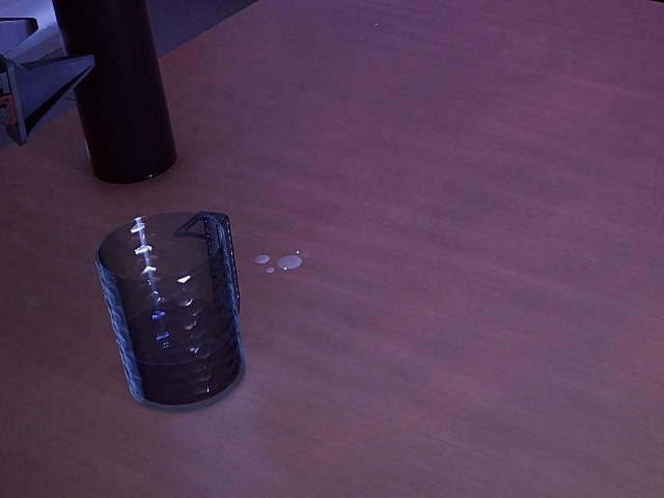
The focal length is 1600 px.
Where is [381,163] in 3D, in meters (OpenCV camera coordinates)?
(0.036, -0.063, 1.180)

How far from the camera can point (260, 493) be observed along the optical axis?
882 mm

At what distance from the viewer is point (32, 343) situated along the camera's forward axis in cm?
103.4

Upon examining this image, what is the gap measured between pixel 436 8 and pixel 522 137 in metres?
0.255

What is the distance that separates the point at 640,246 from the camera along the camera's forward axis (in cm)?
104.3

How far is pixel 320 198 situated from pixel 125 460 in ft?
0.972

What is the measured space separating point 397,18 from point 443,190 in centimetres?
30.5

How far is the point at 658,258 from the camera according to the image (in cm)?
102.9

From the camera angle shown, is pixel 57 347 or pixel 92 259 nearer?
pixel 57 347

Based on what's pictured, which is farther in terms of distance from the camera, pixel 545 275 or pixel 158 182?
pixel 158 182

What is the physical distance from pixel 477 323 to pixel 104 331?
0.241m

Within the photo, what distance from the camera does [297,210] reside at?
113.7cm

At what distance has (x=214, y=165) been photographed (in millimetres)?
1208

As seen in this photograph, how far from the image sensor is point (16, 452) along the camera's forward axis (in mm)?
939

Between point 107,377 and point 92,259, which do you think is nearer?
point 107,377

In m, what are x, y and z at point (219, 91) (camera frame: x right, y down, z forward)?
(-0.092, -0.129, 1.315)

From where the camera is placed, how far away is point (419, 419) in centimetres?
91.9
